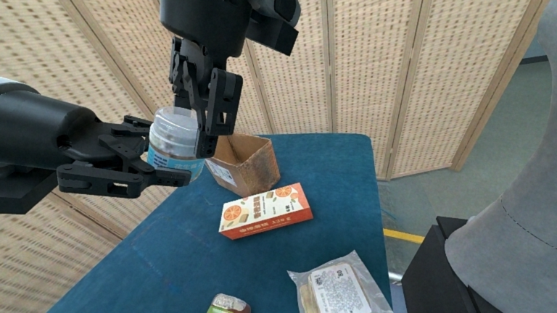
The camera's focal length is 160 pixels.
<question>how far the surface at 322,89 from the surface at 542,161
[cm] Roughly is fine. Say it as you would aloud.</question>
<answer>ninety-three centimetres</answer>
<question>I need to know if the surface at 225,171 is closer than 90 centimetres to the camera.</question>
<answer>yes</answer>
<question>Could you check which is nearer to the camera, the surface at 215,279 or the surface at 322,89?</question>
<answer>the surface at 215,279</answer>
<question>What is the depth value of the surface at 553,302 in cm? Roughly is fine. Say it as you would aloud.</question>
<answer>eighteen centimetres</answer>
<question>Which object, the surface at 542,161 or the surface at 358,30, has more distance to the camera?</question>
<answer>the surface at 358,30</answer>
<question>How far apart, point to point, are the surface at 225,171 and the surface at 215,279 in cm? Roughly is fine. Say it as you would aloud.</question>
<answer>twenty-five centimetres</answer>
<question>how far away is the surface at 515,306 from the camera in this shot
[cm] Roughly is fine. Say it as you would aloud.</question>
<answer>twenty-one centimetres</answer>
